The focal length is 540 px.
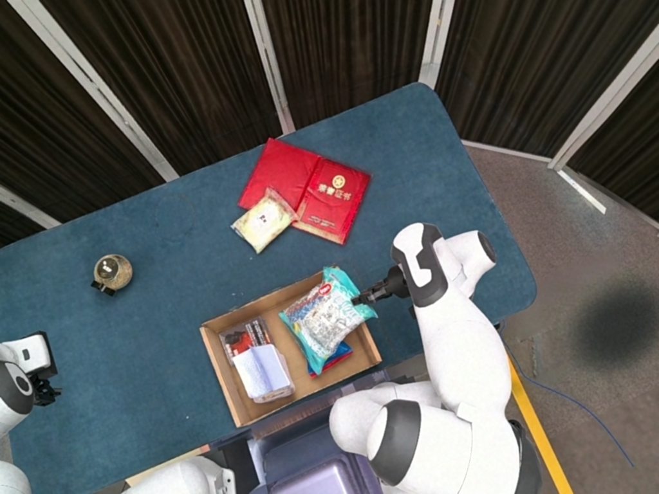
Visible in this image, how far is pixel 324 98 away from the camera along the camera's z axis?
2.038 meters

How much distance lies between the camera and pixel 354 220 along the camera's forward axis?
1.478 metres

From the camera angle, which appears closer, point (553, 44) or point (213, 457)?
point (213, 457)

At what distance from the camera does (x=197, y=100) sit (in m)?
1.797

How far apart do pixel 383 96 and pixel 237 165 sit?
465 millimetres

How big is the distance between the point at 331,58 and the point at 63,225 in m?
0.978

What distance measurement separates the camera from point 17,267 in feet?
4.919

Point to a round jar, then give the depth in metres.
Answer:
(106, 269), 1.407 metres

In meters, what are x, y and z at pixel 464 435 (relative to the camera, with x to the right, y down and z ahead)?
(0.162, 0.225, 0.648)

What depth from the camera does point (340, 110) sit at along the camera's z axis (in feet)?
6.951

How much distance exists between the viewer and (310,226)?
4.834ft

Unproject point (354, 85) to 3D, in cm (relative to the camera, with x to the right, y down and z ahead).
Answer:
(9.1, -57.9, 195.1)

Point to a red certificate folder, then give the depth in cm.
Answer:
(321,200), 149.2 cm

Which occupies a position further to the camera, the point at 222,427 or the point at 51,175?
the point at 51,175

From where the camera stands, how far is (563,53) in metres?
1.601

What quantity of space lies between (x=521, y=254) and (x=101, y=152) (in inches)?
53.59

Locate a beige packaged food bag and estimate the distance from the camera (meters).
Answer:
(270, 220), 1.457 meters

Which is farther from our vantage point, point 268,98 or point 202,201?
point 268,98

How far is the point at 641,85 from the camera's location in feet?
5.318

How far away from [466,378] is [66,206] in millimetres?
1832
